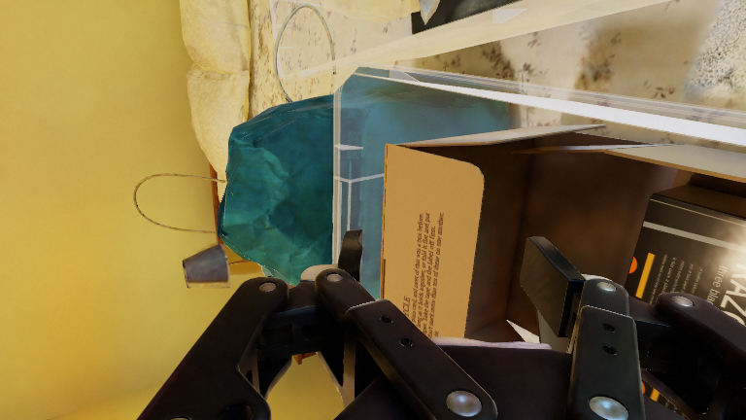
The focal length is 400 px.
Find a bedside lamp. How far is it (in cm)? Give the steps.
Position in the image: (196, 272)
Edges: (216, 245), (216, 288)
Span in pixels = 288 - 245 = 43 px
Actual span ≈ 21.2 cm
Depth = focal length × actual span / span in pixels = 400 × 21.2 / 43 = 197.2 cm
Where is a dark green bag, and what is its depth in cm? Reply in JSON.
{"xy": [260, 189], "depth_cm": 47.1}
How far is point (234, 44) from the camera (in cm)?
135.7
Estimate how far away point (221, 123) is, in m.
1.49
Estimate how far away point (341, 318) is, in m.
0.10
